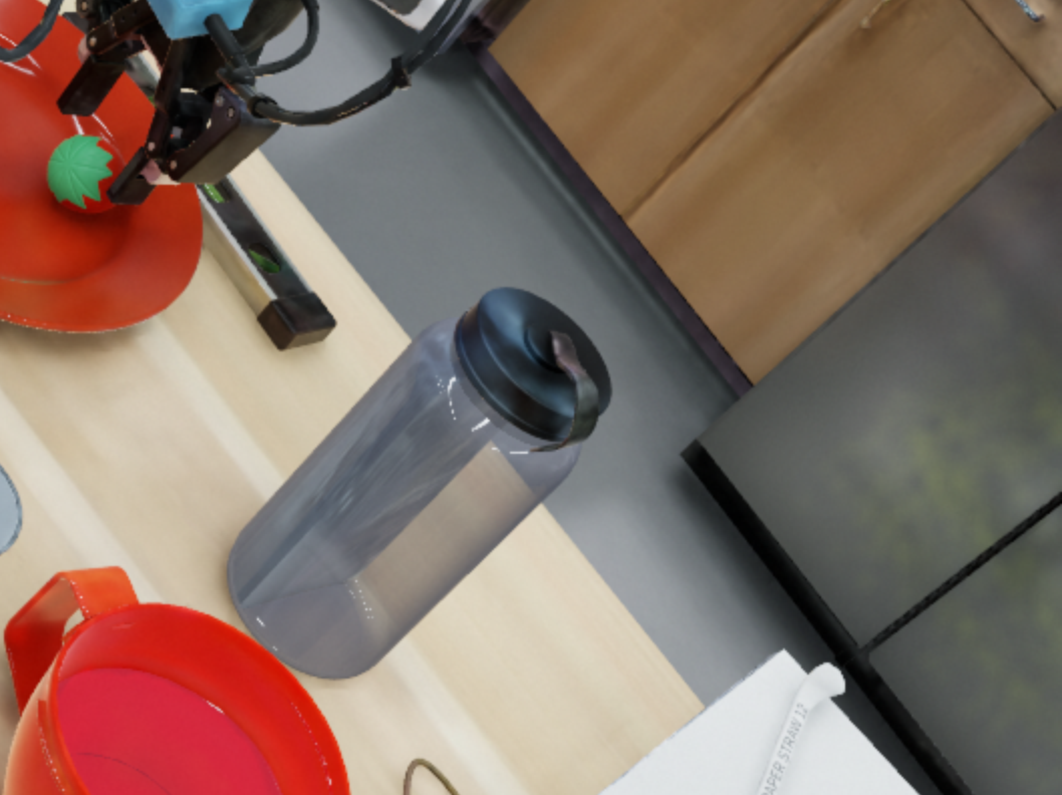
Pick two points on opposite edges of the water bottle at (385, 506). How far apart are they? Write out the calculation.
Actual size ≈ 8.9 cm
Opposite edges: (321, 442), (460, 581)
Size in pixels = √((460 - 321)² + (581 - 442)²) = 197 px
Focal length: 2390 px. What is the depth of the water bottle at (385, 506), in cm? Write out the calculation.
Distance from the camera = focal length · actual size / size in pixels = 2390 · 8.9 / 197 = 108.0 cm
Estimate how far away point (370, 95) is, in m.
0.922
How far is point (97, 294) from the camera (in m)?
1.177
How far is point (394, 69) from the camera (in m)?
0.911
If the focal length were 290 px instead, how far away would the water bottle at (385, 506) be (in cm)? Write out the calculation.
Distance from the camera = focal length · actual size / size in pixels = 290 · 8.9 / 197 = 13.1 cm
